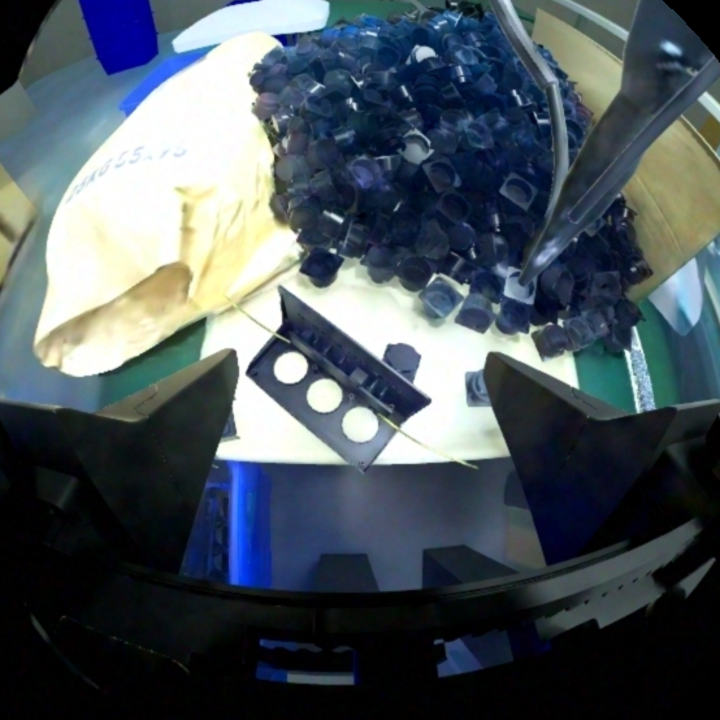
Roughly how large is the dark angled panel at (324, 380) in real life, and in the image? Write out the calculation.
Actual size ≈ 18.0 cm
Edges: (270, 338), (394, 434)
Size in the image = √((394 − 270)² + (434 − 338)²) = 157 px
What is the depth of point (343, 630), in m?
0.027
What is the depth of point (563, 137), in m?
0.130
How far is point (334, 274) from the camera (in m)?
0.393
